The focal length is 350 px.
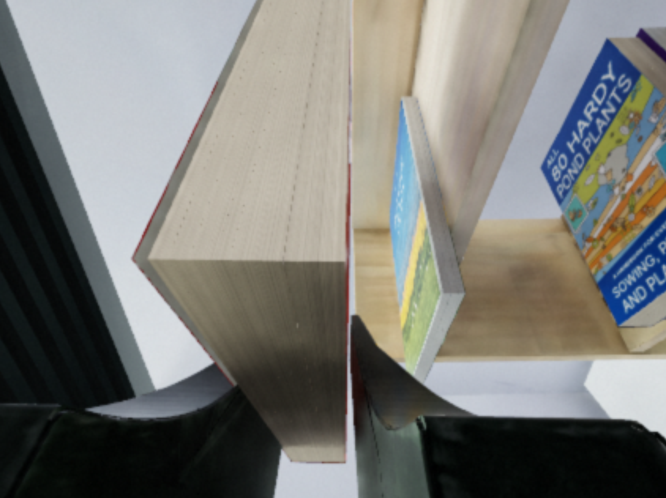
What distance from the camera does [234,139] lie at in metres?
0.056

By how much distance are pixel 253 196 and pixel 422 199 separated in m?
0.204

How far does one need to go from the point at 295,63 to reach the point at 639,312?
312 millimetres

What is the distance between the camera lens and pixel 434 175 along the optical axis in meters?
0.247

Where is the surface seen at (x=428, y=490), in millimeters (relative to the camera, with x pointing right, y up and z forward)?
(7, -17, 23)

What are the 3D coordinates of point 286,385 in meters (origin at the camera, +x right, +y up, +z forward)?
(-0.010, -0.028, 0.070)

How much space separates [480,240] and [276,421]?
0.415m

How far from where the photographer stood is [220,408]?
62 mm

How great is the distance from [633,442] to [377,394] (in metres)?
0.047

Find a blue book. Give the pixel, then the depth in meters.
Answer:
[652,136], 0.252 meters

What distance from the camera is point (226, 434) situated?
0.065 metres

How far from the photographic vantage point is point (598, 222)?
302 mm

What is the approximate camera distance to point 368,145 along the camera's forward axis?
37.8 cm

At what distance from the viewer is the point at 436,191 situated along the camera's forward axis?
0.236m

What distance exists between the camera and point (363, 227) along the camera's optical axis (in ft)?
1.540

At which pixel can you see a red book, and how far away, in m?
(281, 286), 0.043 m

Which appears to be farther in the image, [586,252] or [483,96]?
[586,252]

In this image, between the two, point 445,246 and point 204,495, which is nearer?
point 204,495

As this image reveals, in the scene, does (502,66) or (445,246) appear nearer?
(502,66)
